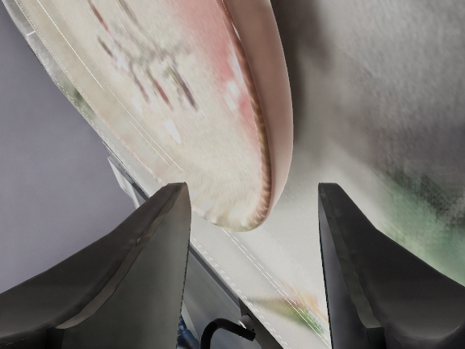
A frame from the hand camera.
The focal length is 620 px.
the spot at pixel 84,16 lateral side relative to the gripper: Left
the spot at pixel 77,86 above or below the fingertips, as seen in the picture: Above
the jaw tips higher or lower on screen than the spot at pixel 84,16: Lower
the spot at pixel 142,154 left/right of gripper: Left
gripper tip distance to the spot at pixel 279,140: 12 millimeters
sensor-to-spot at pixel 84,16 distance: 254 millimeters
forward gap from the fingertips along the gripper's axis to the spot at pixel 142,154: 85 millimeters
